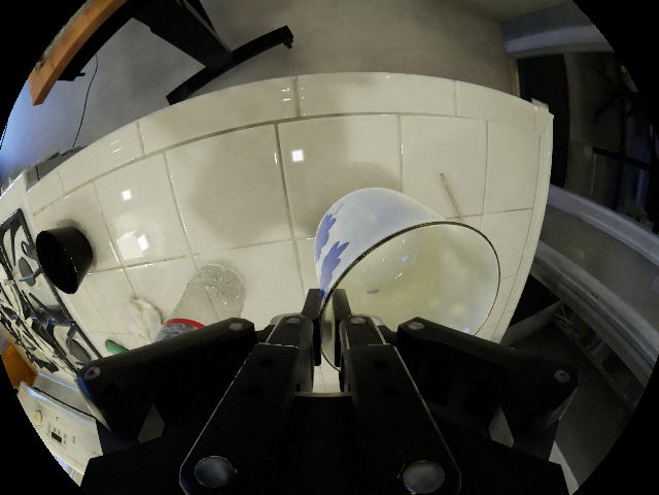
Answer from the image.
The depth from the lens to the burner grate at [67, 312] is 23.4cm.
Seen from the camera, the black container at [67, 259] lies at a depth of 19.0cm.
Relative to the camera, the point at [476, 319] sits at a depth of 10.8cm.
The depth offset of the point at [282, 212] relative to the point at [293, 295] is -4.2cm.
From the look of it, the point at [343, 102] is 18.1cm from the camera.
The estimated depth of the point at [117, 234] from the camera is 19.8cm.
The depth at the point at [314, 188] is 21.2cm.
